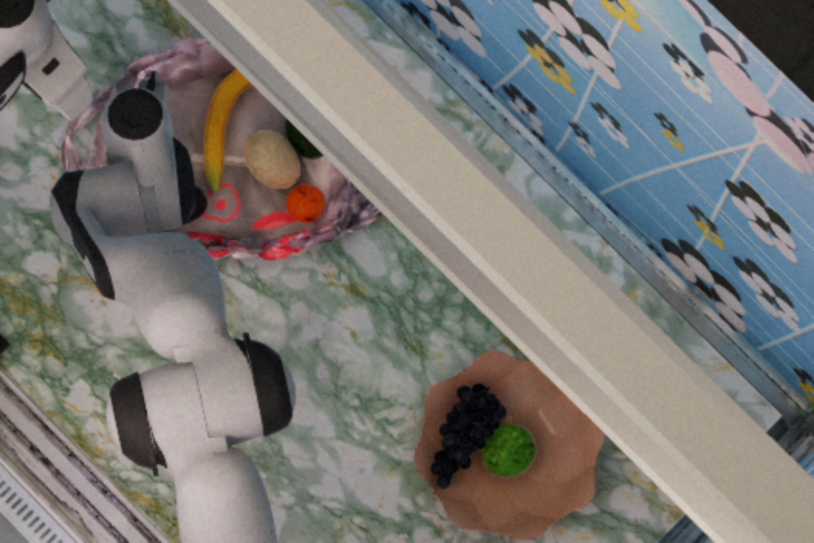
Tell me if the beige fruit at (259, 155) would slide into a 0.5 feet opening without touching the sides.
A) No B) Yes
B
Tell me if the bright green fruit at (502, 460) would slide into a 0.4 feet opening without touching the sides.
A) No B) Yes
B
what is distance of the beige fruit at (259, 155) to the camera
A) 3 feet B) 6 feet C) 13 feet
C
